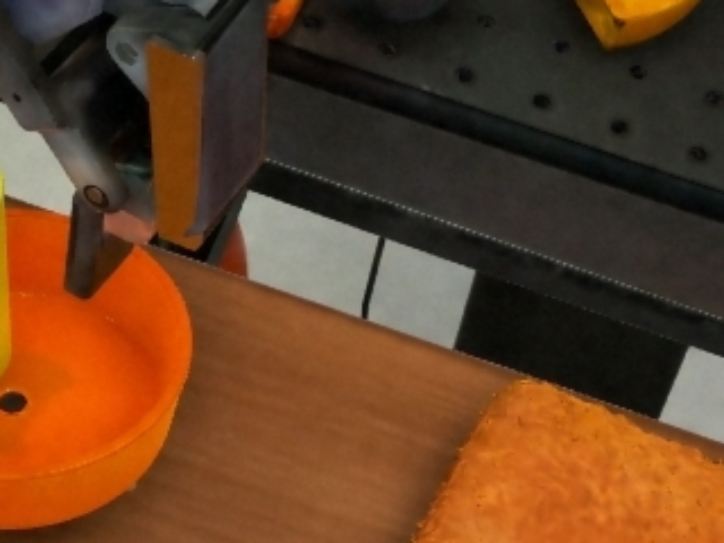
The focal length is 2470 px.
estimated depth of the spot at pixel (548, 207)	0.759 m.
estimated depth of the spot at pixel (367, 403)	0.647 m.
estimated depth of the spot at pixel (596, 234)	0.755 m.
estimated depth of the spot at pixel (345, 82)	0.774 m.
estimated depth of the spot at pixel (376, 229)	0.760 m.
